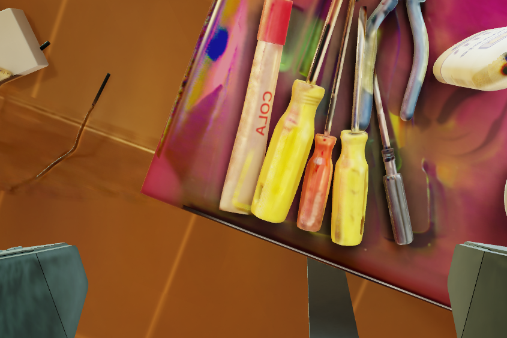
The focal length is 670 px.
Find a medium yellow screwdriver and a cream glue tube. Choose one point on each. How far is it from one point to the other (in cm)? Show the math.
Medium yellow screwdriver: pixel (348, 230), depth ≈ 53.3 cm
Cream glue tube: pixel (246, 171), depth ≈ 53.8 cm
Difference across the image ≈ 9.5 cm
Depth difference = 53.8 - 53.3 = 0.5 cm
Distance = sqrt(difference across the image^2 + depth difference^2) = sqrt(9.5^2 + 0.5^2) = 9.5 cm
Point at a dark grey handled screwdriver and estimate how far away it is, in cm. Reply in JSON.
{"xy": [404, 222], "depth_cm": 54.1}
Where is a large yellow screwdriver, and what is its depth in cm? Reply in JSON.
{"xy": [271, 186], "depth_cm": 52.3}
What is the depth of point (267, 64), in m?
0.515
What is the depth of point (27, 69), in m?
1.327
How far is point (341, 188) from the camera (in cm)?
52.8
